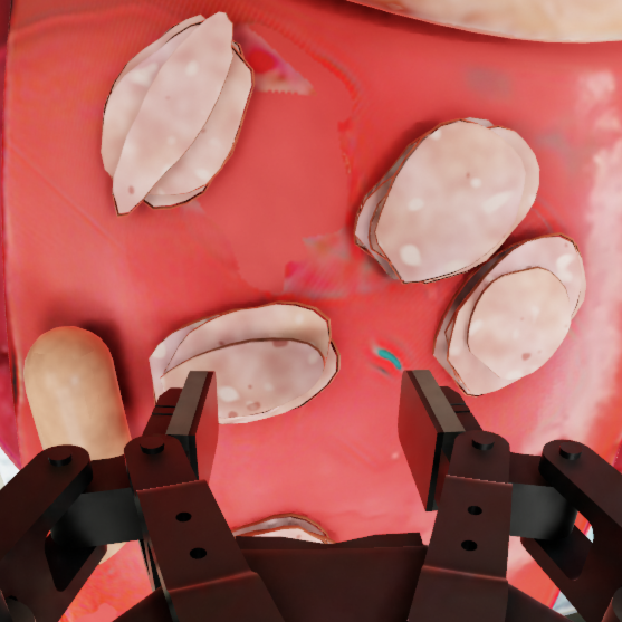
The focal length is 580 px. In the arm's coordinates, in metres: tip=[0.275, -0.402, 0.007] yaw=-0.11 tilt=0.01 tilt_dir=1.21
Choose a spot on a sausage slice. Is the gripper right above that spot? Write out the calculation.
Sausage slice: pixel (447, 229)
Where the gripper would land: (304, 354)
Error right in the image ≈ 0.046 m
Error up in the image ≈ 0.043 m
Image right, in the arm's axes = (cos(yaw), sin(yaw)) = (cos(-0.11), sin(-0.11)) = (0.994, -0.110)
Image up, in the arm's axes = (-sin(yaw), cos(yaw)) = (0.110, 0.994)
Move = error right × image right + error up × image up = 0.046 × (0.994, -0.110) + 0.043 × (0.110, 0.994) = (0.050, 0.038) m
Goal = tip + move = (0.275, -0.402) + (0.050, 0.038) = (0.325, -0.364) m
Distance to move = √(0.050² + 0.038²) = 0.063 m
Lined up (within 0.02 m)? 0.063 ≥ 0.02, so no
